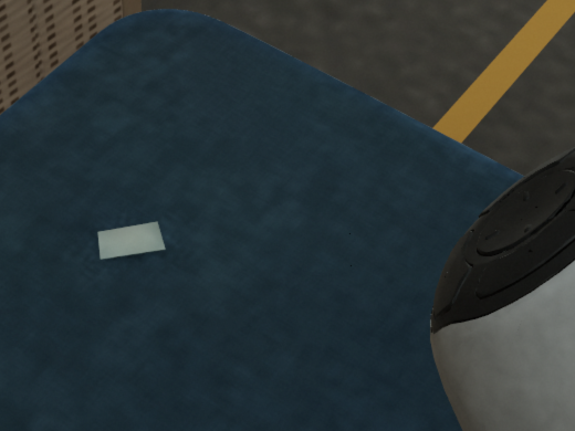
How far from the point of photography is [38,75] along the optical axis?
141.5cm

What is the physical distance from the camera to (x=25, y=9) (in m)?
1.326

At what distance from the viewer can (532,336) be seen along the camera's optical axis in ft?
0.941

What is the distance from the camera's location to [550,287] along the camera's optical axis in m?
0.283

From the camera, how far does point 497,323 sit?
291 mm

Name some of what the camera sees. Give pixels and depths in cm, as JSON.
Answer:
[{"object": "small white rectangle", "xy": [127, 242], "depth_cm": 70.8}]

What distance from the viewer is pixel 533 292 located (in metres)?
0.285

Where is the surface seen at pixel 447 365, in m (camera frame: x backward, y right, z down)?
(-0.312, 0.039, 0.037)

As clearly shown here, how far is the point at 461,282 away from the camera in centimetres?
30.9

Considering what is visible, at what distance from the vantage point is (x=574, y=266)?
28.2 centimetres
